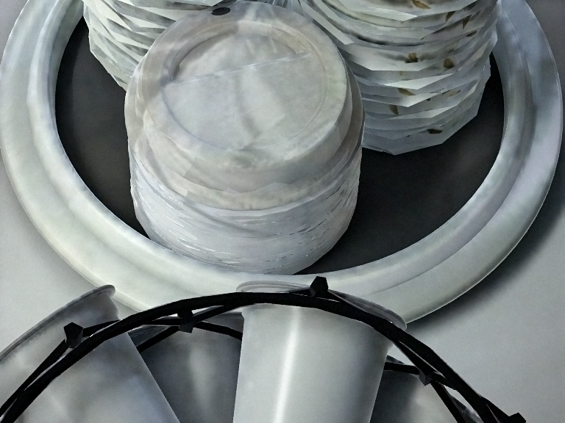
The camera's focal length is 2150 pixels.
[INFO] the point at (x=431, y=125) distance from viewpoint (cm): 91
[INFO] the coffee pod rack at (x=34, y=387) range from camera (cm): 57
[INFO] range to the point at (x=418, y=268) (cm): 88
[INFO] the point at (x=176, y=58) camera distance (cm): 85
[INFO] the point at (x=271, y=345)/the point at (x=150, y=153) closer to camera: point at (x=271, y=345)
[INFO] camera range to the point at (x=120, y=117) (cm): 92
